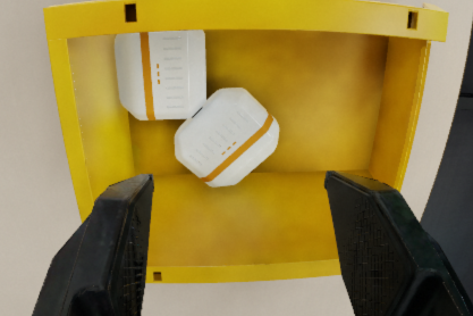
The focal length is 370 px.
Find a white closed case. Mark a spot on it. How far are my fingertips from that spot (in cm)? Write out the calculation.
Where the fingertips would meet: pixel (242, 174), depth ~ 10.8 cm
White closed case: pixel (244, 139), depth ~ 18.5 cm
Forward = object depth - fingertip depth = 18.5 - 10.8 = 7.7 cm
Right of the fingertips ~ 1.2 cm
Down from the fingertips ~ -1.4 cm
Total distance = sqrt(forward**2 + right**2 + down**2) = sqrt(7.7**2 + 1.2**2 + (-1.4)**2) = 7.9 cm
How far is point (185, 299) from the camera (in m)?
0.280
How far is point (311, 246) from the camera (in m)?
0.163
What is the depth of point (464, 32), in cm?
17.6
